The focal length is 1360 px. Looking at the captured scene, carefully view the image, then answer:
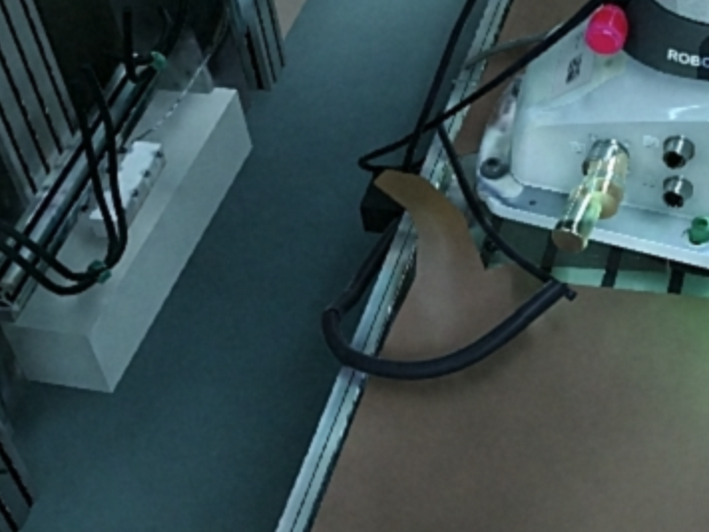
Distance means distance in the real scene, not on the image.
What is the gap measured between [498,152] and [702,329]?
0.558 feet

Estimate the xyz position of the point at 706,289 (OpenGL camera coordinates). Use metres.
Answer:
(0.209, -0.014, -0.804)

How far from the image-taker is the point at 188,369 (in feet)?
5.981

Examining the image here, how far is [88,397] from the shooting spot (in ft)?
5.957

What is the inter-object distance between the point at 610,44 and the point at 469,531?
0.270m

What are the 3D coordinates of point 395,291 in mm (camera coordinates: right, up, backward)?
(25, -16, -842)

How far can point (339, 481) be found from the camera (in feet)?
2.441

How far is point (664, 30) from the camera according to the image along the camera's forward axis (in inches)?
28.22

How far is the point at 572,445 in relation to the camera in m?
0.738

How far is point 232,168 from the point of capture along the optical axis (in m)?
2.066

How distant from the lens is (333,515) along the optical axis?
2.393ft

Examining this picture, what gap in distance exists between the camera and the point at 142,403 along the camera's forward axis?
179.4 cm

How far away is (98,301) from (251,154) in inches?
17.28

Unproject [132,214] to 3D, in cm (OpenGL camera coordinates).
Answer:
(-30.2, 7.1, -186.7)

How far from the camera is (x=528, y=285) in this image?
81.0 centimetres
